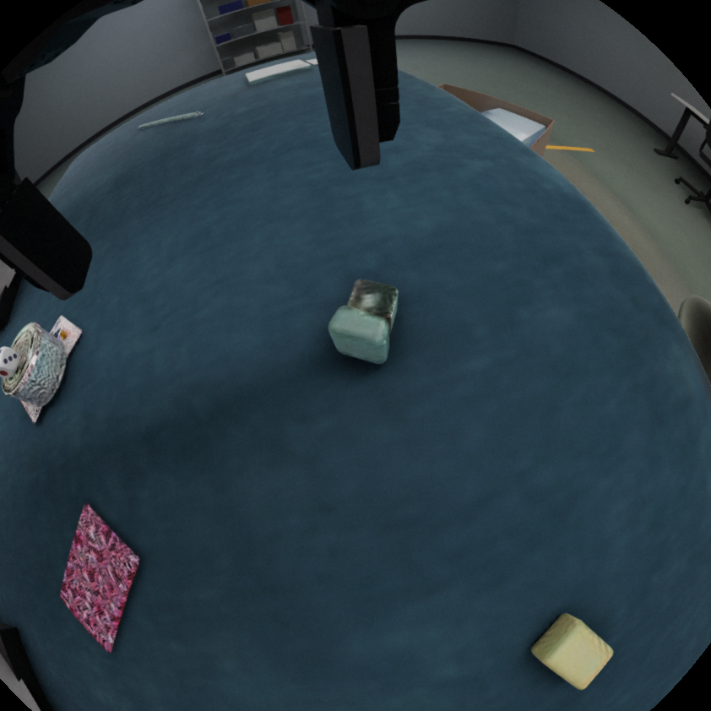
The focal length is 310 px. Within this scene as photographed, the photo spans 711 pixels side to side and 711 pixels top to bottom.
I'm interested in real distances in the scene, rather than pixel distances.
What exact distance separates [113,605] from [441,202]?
0.33 meters

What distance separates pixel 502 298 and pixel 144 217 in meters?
0.30

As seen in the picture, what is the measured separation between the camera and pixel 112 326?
0.584 ft

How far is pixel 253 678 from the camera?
0.286ft

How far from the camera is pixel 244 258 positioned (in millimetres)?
188

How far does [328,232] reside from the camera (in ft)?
0.63

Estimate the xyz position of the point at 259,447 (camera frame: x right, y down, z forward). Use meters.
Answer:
(-0.045, 0.043, 0.138)

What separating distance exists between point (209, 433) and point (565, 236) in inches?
10.26

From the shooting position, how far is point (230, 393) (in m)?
0.15

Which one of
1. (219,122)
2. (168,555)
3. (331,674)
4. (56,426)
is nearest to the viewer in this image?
(331,674)

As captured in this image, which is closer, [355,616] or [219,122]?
[355,616]

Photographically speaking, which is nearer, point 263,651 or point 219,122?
point 263,651

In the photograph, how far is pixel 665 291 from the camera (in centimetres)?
98.6

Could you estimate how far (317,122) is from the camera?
0.882ft

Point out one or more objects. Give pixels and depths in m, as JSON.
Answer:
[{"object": "joined rounded blocks", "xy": [364, 318], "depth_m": 0.132}, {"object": "yellow block", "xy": [557, 646], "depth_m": 0.074}, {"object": "round tin", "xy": [56, 354], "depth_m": 0.156}]

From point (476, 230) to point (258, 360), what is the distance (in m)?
0.16

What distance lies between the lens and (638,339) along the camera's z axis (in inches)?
5.75

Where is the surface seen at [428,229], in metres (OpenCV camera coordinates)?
(0.047, -0.081, 0.187)
